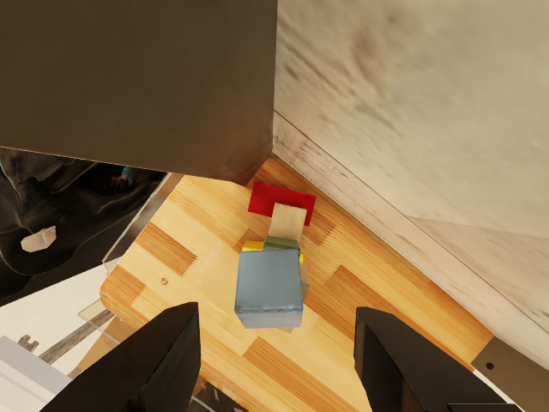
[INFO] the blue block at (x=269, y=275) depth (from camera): 101 millimetres
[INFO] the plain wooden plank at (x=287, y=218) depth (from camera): 192 millimetres
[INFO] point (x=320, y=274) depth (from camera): 241 millimetres
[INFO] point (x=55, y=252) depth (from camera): 327 millimetres
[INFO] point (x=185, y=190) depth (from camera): 235 millimetres
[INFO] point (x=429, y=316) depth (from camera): 245 millimetres
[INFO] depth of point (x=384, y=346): 57 millimetres
